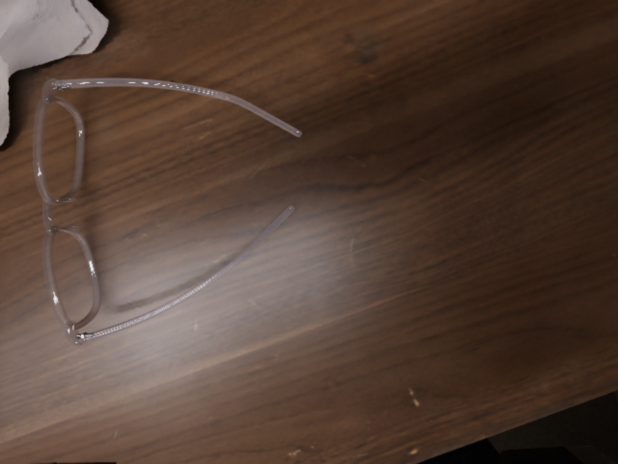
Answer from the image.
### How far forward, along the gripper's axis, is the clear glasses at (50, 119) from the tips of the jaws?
8.0 inches

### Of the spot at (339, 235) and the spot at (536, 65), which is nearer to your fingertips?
the spot at (339, 235)

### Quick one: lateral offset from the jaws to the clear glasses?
5.6 inches to the left

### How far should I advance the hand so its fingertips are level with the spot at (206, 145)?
9.3 inches

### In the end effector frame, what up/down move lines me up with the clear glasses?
3.7 inches up

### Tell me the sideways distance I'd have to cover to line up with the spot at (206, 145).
2.4 inches to the left

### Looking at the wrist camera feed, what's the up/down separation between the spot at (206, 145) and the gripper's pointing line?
3.2 inches up

